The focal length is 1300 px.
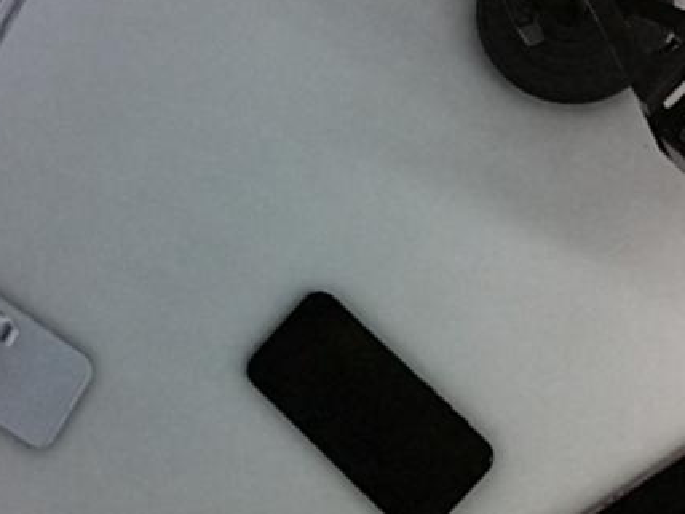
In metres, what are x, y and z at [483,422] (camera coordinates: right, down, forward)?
(0.082, 0.096, 0.768)

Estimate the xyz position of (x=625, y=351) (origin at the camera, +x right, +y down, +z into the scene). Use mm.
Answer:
(162, 54, 755)

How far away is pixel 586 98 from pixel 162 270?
27.8 centimetres

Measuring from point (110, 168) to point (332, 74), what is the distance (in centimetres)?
15.3

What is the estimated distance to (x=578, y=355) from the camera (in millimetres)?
760

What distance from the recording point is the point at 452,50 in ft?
2.562

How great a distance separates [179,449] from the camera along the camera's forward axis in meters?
0.799

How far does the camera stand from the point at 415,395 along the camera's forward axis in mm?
764

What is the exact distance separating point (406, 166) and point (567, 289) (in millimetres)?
120

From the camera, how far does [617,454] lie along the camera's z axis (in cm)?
75.3

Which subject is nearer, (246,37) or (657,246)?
(657,246)

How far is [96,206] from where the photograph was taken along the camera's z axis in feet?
2.678

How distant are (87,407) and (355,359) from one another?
17.4 cm

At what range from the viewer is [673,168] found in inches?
29.73

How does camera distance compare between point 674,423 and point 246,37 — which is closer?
point 674,423

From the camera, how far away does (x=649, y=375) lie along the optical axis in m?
0.752

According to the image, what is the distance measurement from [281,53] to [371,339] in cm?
18.5

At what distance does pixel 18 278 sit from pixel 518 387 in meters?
0.320

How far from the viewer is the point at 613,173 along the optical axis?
0.761 metres

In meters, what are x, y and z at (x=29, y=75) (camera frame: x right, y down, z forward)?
(-0.202, -0.117, 0.829)
